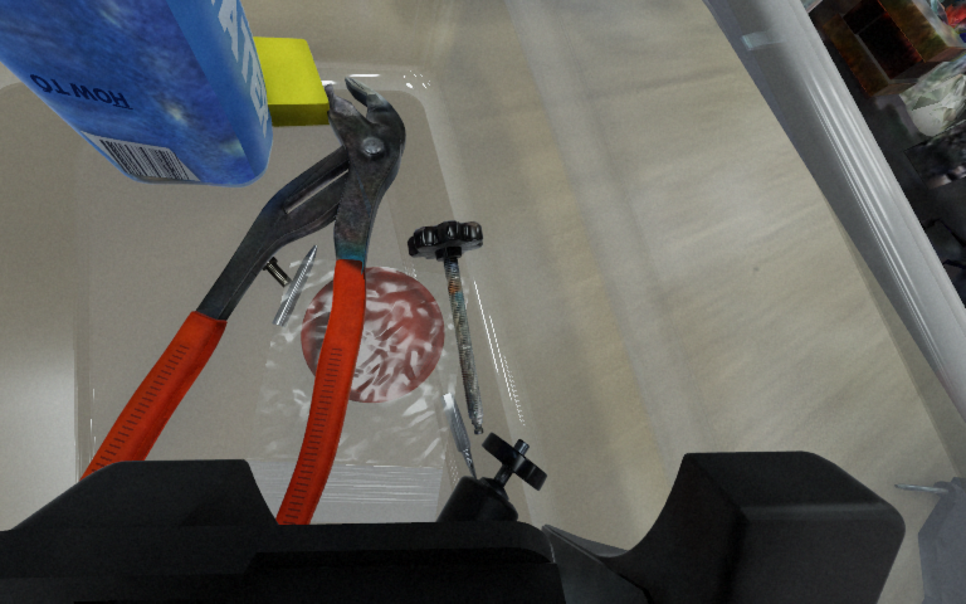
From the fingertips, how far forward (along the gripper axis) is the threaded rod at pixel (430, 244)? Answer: 4.8 cm
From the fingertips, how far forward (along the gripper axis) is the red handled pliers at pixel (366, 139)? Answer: 8.2 cm
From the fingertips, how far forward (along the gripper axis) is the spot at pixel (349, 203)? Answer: 6.0 cm
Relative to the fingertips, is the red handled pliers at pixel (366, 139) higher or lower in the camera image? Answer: higher
